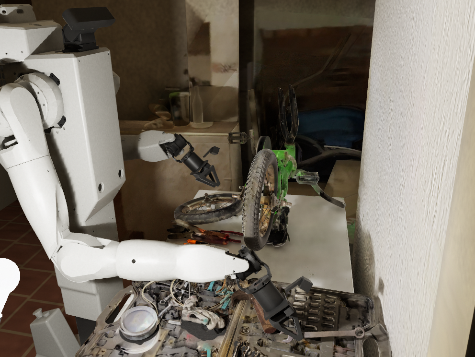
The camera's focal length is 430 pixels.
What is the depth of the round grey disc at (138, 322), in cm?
111.4
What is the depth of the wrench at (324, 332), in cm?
99.9
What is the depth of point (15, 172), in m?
1.08
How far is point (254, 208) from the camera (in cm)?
118.8
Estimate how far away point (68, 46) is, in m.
1.18
